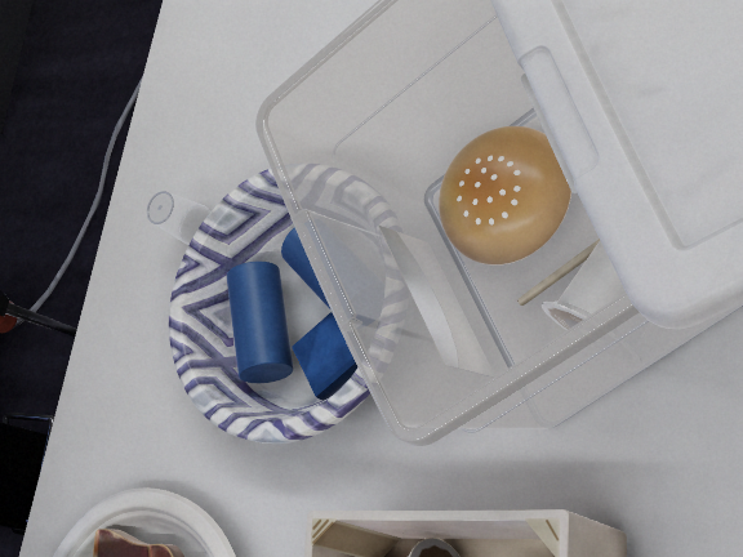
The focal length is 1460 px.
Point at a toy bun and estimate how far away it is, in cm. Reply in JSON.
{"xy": [510, 206], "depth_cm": 70.6}
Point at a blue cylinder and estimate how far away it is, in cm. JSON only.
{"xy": [267, 342], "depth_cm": 77.0}
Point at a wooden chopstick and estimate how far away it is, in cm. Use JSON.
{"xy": [554, 279], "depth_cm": 70.3}
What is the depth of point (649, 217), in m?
0.546
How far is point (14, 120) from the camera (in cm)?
219.3
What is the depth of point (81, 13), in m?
2.168
